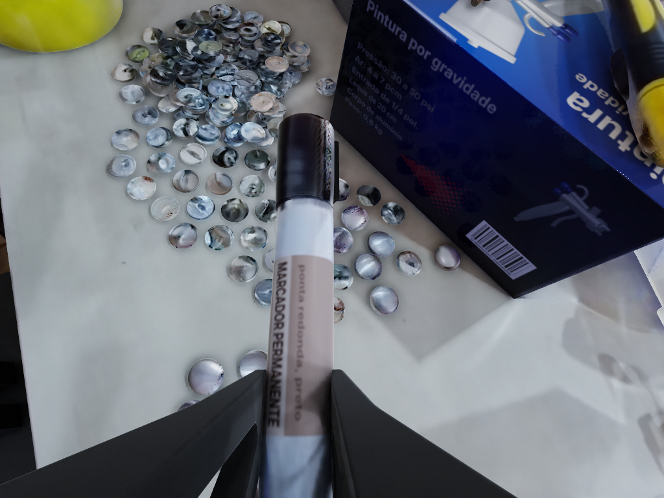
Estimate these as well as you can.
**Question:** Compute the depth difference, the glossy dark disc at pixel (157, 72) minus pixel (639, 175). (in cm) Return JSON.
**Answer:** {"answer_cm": 12.6}

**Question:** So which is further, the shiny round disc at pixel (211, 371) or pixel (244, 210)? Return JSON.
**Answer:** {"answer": "pixel (244, 210)"}

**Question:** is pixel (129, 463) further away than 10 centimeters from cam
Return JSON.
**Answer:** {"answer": false}

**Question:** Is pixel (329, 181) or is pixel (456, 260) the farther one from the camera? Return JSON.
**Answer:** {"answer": "pixel (456, 260)"}

